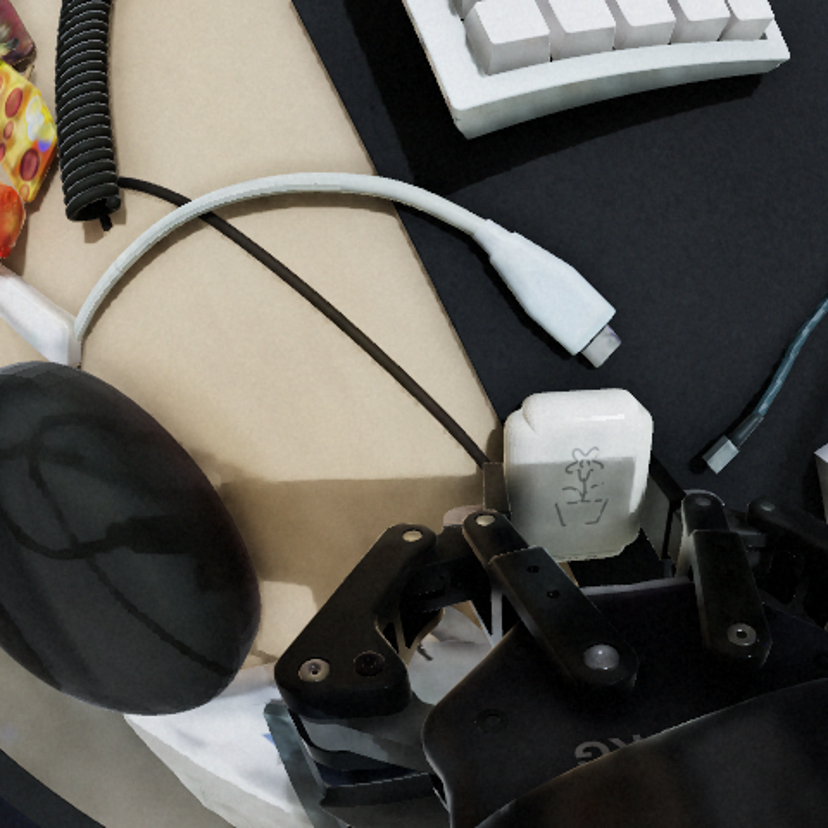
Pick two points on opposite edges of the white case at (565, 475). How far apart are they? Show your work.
Actual span ≈ 4.5 cm
Edges: (504, 475), (646, 475)
Apparent span = 646 − 504 = 142 px
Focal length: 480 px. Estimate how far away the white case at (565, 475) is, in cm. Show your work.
Depth = focal length × actual span ÷ apparent span = 480 × 4.5 ÷ 142 = 15.2 cm
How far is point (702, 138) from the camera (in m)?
0.130
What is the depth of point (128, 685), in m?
0.146
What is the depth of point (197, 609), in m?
0.142
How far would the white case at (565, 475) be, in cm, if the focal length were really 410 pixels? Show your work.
Depth = focal length × actual span ÷ apparent span = 410 × 4.5 ÷ 142 = 13.0 cm
